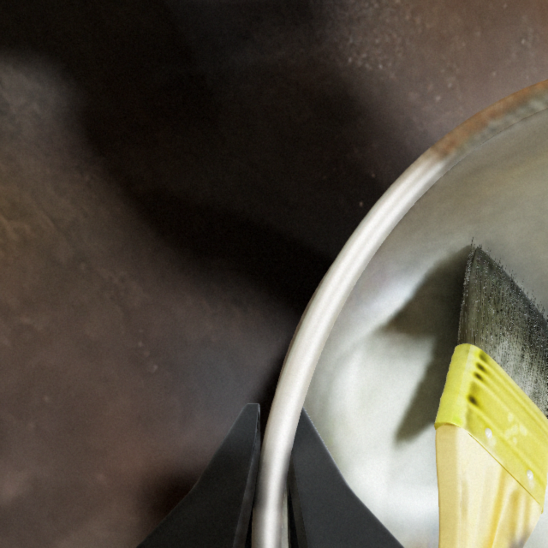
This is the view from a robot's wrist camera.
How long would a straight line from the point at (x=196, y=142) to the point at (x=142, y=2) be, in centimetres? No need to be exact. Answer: 5 cm
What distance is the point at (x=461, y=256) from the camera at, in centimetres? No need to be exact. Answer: 17 cm
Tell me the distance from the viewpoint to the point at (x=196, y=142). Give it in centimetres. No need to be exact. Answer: 18 cm
